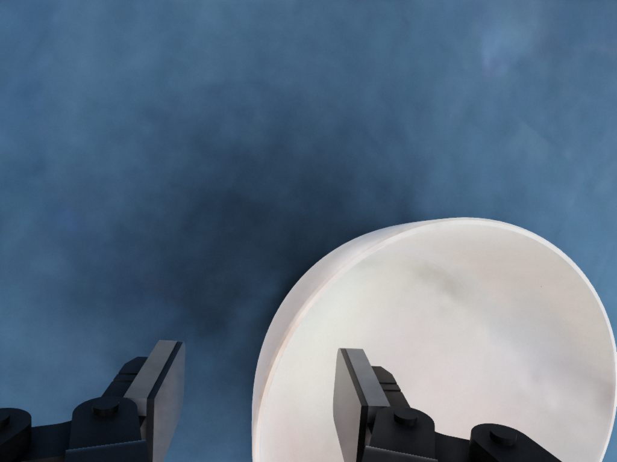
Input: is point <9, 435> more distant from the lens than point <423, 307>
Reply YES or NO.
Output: NO.
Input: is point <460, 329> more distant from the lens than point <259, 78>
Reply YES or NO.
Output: YES.
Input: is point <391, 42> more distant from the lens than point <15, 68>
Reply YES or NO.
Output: YES.
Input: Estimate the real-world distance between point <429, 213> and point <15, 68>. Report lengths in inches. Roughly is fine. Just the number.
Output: 6
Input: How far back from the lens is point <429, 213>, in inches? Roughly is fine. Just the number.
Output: 8
